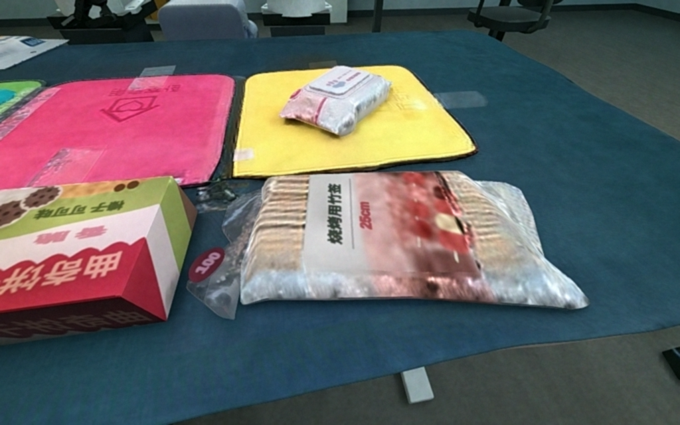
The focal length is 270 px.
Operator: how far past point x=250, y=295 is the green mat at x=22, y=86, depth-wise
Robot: The green mat at x=22, y=86 sits 23 centimeters further back.
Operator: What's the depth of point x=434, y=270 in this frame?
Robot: 18 centimeters, roughly.
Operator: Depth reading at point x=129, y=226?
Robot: Point x=129, y=226 sits about 17 centimeters away.
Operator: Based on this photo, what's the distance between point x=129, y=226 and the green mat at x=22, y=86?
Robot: Just about 48 centimeters.
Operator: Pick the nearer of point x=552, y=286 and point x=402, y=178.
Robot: The closer one is point x=552, y=286.
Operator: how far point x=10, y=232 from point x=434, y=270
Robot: About 28 centimeters apart.
